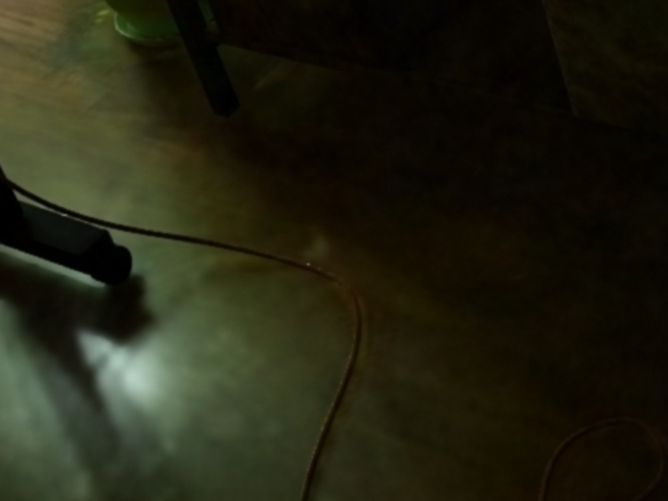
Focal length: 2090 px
point (651, 55) range from camera	1.96 m
point (613, 29) range from camera	1.97 m
estimated 3D distance, point (613, 29) to point (562, 52)	0.08 m
point (562, 52) camera range	2.04 m
farther from viewpoint point (593, 35) vs point (163, 29)	point (163, 29)
